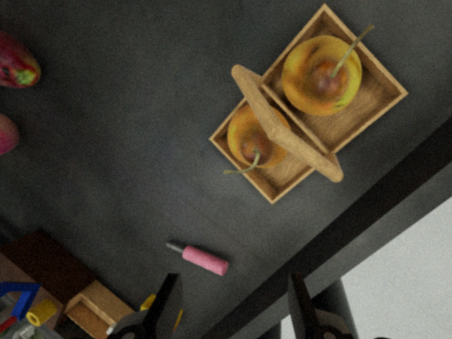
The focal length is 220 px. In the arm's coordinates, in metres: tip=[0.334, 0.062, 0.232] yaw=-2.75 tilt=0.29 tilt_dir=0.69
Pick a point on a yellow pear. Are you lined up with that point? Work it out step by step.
Yellow pear: pixel (333, 78)
Going straight down, the gripper lands at: (279, 183)
Gap right in the picture: about 0.049 m
Gap up in the picture: about 0.122 m
Picture right, in the arm's axes = (cos(yaw), sin(yaw)) = (cos(-2.75), sin(-2.75)) = (-0.924, -0.382)
Picture up, in the arm's axes = (-sin(yaw), cos(yaw)) = (0.382, -0.924)
Move = gap right * picture right + gap up * picture up = 0.049 * (-0.924, -0.382) + 0.122 * (0.382, -0.924) = (0.001, -0.131) m
New position = tip + move = (0.334, 0.062) + (0.001, -0.131) = (0.335, -0.069) m
Distance to move = sqrt(0.001^2 + (-0.131)^2) = 0.131 m
Lined up (within 0.02 m)? 0.131 >= 0.02, so no
